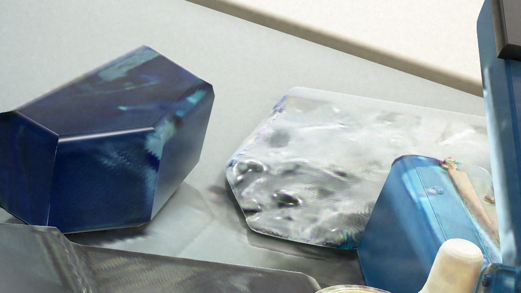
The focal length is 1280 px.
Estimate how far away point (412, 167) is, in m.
0.732
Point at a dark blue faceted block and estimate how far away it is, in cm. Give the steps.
Location: (92, 145)
Edge pixels: (73, 77), (143, 223)
Apparent size = sqrt((143 - 73)**2 + (223 - 77)**2) = 162 px
Actual size ~ 9.4 cm
Distance = focal length * actual size / apparent size = 1280 * 9.4 / 162 = 74.3 cm
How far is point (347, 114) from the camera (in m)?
0.939
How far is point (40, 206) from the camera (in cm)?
69.1
